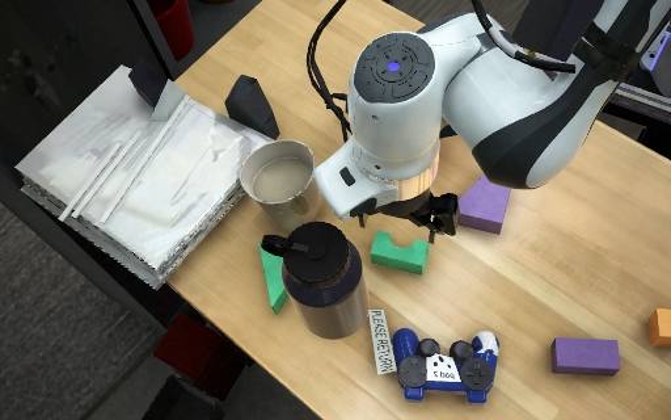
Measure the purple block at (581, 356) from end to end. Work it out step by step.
True size ≈ 7.9 cm
Opposite edges: (551, 355), (619, 358)
Size in the image = √((619 − 551)² + (358 − 355)²) = 68 px
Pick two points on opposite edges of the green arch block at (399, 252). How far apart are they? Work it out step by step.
True size ≈ 7.7 cm
Opposite edges: (372, 245), (426, 259)
Size in the image = √((426 − 372)² + (259 − 245)²) = 56 px
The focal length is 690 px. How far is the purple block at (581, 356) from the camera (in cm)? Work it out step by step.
Depth = focal length × true size ÷ size in the image = 690 × 7.9 ÷ 68 = 80.2 cm
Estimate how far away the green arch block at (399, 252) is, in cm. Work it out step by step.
Depth = focal length × true size ÷ size in the image = 690 × 7.7 ÷ 56 = 94.9 cm
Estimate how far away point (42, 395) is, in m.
2.003
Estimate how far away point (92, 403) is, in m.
1.975
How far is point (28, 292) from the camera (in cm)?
216.7
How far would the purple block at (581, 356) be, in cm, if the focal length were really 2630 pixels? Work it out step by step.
Depth = focal length × true size ÷ size in the image = 2630 × 7.9 ÷ 68 = 305.5 cm
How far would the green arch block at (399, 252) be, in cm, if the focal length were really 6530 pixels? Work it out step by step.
Depth = focal length × true size ÷ size in the image = 6530 × 7.7 ÷ 56 = 897.9 cm
